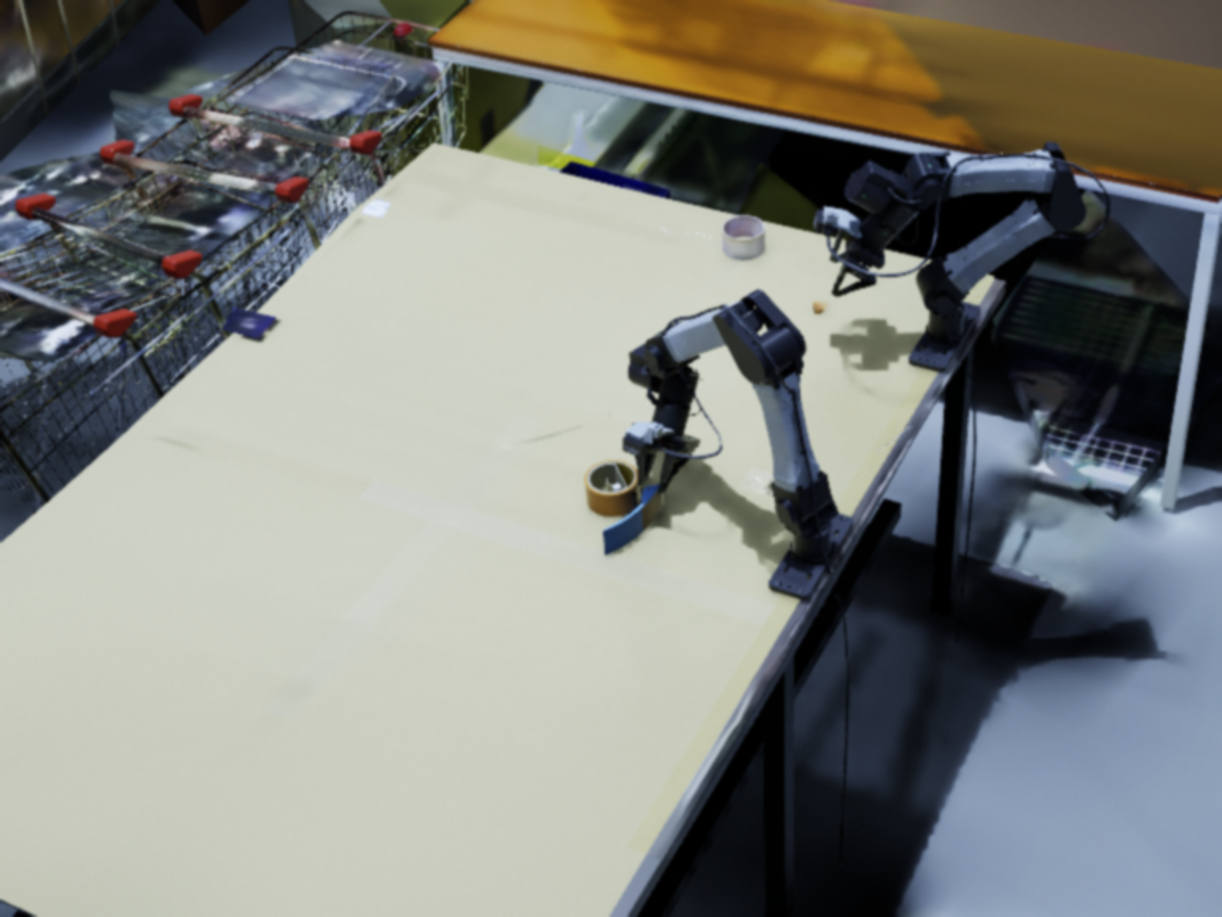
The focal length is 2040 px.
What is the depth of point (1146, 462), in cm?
459.7
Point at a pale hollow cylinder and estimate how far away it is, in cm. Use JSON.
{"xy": [731, 231], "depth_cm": 396.5}
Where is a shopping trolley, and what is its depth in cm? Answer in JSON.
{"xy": [115, 323], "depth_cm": 382.3}
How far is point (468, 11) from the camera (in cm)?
474.3
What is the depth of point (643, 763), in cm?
300.0
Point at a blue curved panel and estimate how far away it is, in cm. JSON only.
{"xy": [649, 503], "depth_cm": 335.5}
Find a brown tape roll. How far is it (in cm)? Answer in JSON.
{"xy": [622, 502], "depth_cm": 338.4}
